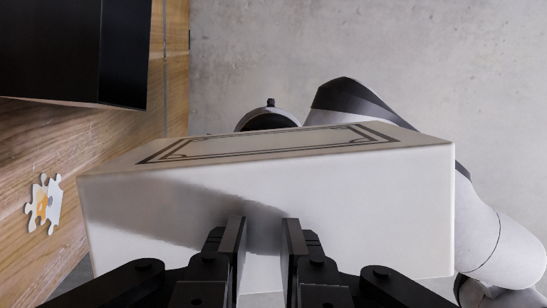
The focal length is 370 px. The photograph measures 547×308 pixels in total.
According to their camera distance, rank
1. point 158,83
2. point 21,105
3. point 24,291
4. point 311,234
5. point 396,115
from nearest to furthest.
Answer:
1. point 311,234
2. point 21,105
3. point 24,291
4. point 396,115
5. point 158,83

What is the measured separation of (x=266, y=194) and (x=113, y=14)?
30.7 cm

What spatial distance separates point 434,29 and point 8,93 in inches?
36.73

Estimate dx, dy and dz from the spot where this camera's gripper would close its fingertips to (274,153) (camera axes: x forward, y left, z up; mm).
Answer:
(15, -4, 38)

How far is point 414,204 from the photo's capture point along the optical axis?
0.159 m

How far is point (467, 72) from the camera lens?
0.967 m

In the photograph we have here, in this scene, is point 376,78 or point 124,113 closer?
point 124,113

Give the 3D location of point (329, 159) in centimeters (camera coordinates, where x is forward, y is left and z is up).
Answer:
(15.6, -2.3, -0.2)

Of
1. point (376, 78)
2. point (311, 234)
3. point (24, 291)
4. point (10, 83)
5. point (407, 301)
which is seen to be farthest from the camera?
point (376, 78)

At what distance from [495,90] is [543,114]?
6.00 inches

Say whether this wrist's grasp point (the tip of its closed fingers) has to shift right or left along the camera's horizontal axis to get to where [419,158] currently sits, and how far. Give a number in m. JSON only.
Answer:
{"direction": "right", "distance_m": 0.065}

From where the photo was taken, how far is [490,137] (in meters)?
1.017

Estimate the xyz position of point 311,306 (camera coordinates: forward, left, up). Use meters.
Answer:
(0.083, -0.009, -0.034)

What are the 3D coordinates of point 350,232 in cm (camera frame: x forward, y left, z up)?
(16.1, -3.3, -3.4)

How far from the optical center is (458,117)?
1001 millimetres

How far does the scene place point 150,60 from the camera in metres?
0.634

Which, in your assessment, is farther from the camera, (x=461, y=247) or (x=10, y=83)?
(x=461, y=247)

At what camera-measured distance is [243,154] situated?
17.3 cm

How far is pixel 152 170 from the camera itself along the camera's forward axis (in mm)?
156

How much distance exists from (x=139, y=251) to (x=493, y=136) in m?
1.083

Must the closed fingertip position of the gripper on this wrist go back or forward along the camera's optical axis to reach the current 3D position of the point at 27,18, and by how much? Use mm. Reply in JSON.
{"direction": "forward", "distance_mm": 110}

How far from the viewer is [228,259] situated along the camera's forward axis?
0.114 m

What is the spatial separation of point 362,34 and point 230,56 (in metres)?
0.336

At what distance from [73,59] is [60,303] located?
8.78 inches

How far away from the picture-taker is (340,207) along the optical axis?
159 mm

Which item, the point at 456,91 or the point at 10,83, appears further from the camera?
the point at 456,91

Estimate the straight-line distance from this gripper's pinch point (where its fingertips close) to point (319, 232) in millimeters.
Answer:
26
